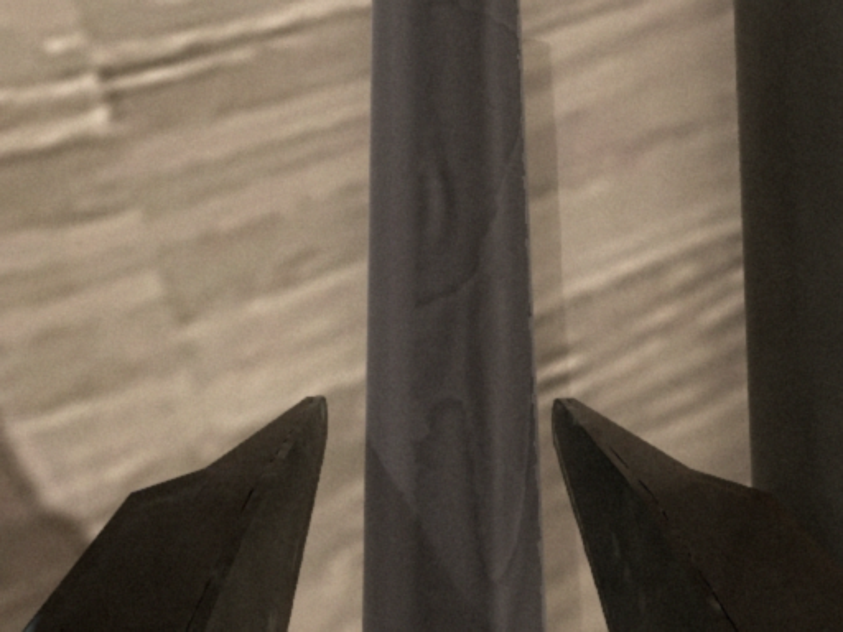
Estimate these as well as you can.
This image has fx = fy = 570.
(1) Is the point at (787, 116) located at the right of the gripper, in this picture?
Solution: Yep.
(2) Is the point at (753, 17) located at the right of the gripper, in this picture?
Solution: Yep.
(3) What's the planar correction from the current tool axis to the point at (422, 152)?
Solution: The gripper should go 0.3 centimetres left and 3.9 centimetres up.
